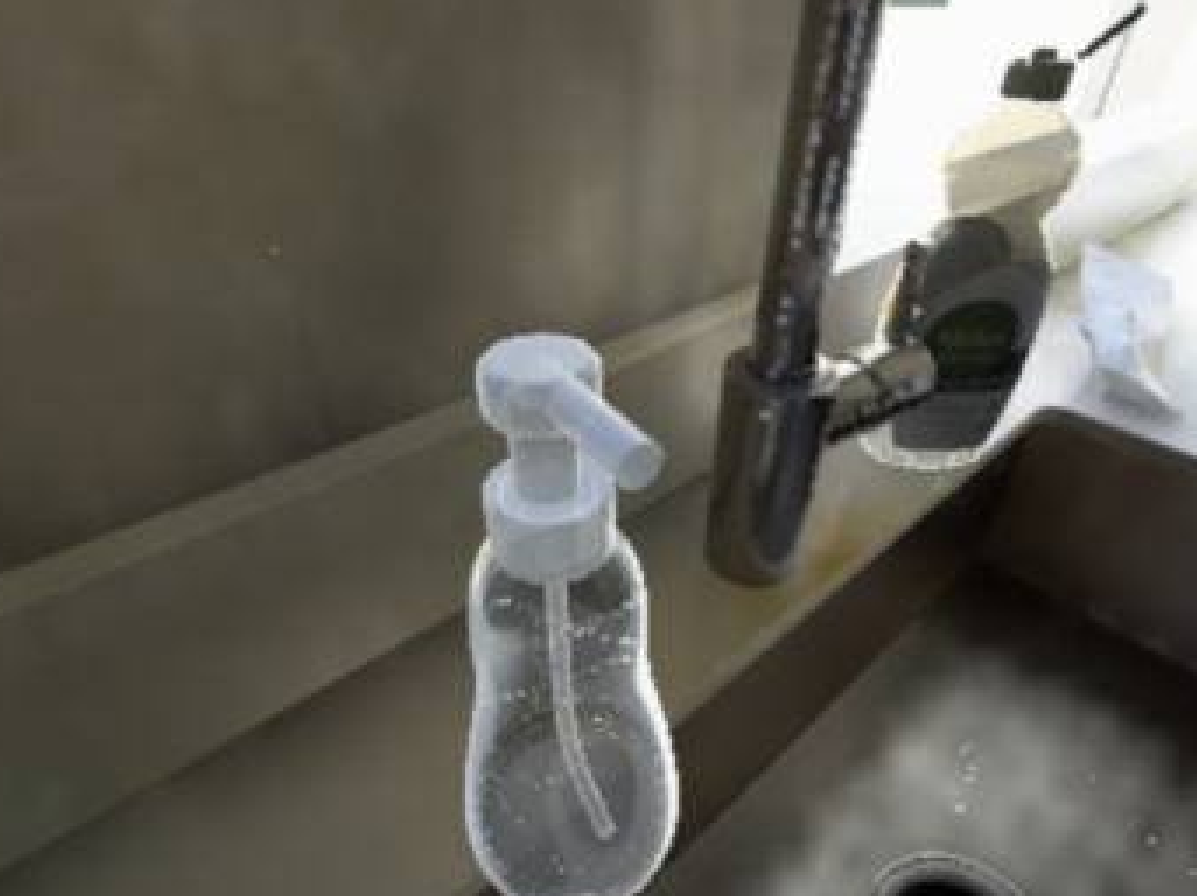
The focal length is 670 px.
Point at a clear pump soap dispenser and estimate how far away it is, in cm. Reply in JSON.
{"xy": [565, 694], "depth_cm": 16.5}
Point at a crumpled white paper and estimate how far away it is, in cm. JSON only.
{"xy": [1114, 288], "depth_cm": 56.3}
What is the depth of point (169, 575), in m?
0.222
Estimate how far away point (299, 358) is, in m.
0.237
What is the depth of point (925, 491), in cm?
40.0
